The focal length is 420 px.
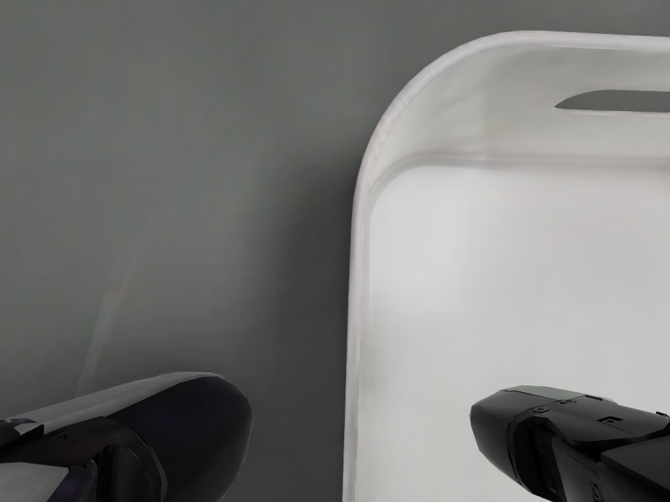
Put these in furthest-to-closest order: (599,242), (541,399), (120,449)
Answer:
(599,242)
(541,399)
(120,449)

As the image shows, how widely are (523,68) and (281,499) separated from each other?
0.622 ft

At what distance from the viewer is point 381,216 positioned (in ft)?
0.606

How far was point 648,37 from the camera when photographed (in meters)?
0.097

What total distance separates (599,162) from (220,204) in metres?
0.172

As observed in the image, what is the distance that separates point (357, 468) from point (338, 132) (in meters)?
0.148

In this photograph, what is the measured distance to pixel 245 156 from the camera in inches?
7.09

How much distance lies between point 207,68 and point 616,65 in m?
0.147

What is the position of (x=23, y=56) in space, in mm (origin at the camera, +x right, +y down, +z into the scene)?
(-126, -79, 170)

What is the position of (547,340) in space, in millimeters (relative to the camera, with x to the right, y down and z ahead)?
(99, 42, 195)

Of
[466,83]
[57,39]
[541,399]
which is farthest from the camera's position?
[57,39]

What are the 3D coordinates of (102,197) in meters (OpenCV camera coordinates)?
(-0.097, -0.022, 0.174)

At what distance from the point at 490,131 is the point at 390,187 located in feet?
0.156

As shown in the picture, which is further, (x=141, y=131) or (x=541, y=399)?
(x=141, y=131)

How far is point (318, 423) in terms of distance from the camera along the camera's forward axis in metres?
0.187

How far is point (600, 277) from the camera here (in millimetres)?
197

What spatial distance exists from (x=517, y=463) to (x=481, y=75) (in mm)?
91

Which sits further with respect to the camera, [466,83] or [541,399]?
[466,83]

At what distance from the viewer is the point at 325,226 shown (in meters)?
0.185

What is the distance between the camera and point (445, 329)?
0.189m

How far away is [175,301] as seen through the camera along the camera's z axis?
0.179 metres

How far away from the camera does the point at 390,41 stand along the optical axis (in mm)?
185

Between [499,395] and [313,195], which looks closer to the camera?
[499,395]
